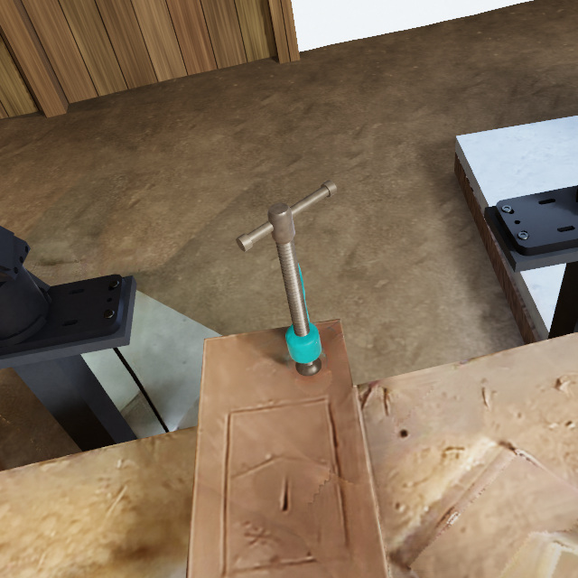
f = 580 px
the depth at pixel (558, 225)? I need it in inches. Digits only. 20.1
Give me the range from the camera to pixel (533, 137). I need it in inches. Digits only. 72.2
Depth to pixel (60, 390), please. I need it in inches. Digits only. 23.2
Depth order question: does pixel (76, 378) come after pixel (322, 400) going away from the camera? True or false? true
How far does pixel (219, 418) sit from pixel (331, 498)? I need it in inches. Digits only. 3.7
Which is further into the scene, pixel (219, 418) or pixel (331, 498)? pixel (219, 418)
